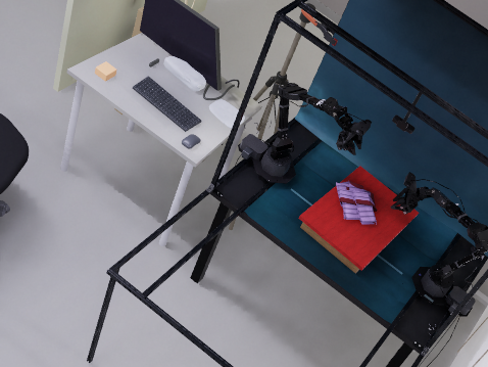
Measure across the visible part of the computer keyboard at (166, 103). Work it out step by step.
Actual size ~ 36.2 cm
Edges: (139, 81), (194, 126)
Size in the image = sqrt((194 - 139)**2 + (126 - 81)**2) = 71 px
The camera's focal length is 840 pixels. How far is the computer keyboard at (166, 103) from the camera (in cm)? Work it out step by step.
Depth = focal length * actual size / size in the image = 840 * 36.2 / 71 = 428.3 cm
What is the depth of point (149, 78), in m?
4.123
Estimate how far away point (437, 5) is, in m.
3.573
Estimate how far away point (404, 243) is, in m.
3.973
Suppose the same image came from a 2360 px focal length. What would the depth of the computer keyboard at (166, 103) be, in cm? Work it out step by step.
Depth = focal length * actual size / size in the image = 2360 * 36.2 / 71 = 1203.3 cm
